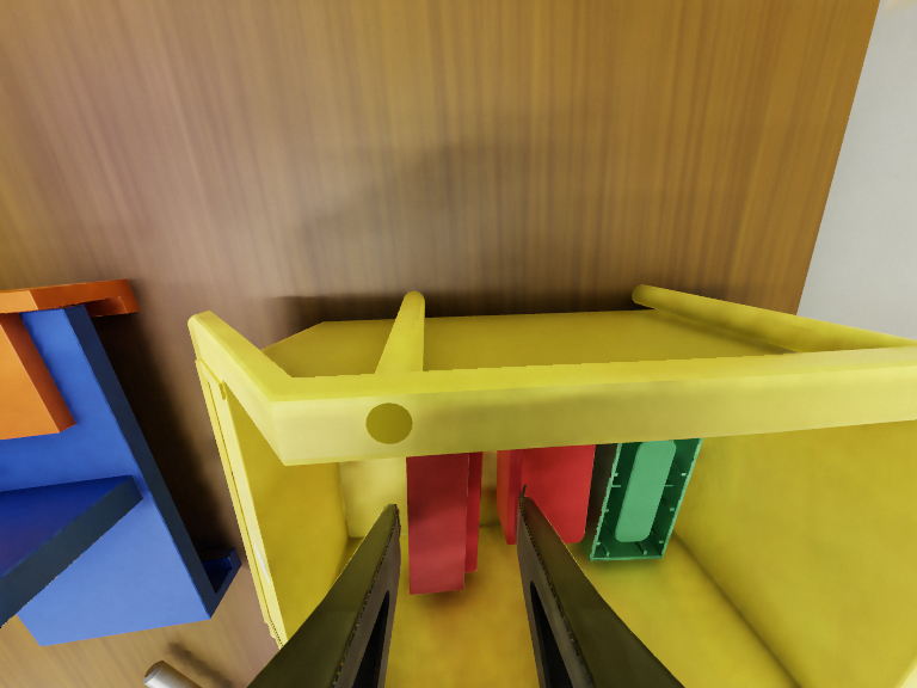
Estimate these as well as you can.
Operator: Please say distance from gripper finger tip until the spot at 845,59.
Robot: 19.2 cm
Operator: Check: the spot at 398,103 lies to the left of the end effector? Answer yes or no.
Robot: Yes
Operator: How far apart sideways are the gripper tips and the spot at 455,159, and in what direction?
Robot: Left 0.1 cm
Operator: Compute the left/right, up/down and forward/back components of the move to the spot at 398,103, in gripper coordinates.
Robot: Left 1.8 cm, then up 11.1 cm, then forward 5.3 cm
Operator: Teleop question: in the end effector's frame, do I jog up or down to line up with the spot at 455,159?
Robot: Up
